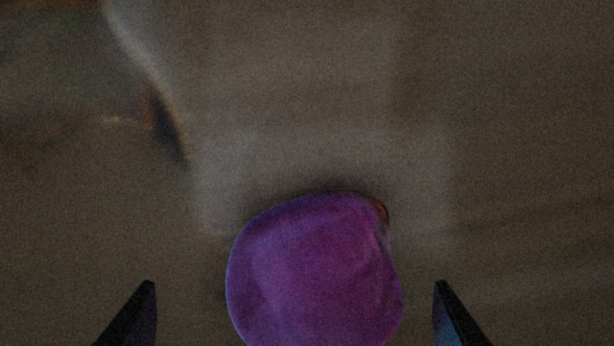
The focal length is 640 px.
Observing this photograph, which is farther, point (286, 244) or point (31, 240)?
point (31, 240)

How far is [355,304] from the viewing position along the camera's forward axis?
160 mm

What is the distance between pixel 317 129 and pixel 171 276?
7.7 cm

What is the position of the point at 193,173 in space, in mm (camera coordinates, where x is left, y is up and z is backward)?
(34, 0, -189)

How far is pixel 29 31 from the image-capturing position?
16.1cm

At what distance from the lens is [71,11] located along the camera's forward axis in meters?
0.158

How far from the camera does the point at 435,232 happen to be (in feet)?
0.670

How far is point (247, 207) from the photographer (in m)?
0.198

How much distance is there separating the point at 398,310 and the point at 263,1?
85 millimetres

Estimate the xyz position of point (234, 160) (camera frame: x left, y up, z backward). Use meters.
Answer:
(0.021, 0.003, -0.186)

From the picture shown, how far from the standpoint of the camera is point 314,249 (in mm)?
163

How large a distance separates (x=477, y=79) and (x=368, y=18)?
0.034 metres

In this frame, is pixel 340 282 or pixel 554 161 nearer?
pixel 340 282

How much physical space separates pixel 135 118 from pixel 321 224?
0.059 metres

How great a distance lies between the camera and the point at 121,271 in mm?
215

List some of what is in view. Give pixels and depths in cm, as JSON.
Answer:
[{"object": "purple toy vegetable", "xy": [335, 287], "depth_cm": 16.0}]

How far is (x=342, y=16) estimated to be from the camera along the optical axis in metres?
0.159

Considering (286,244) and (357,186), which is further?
(357,186)
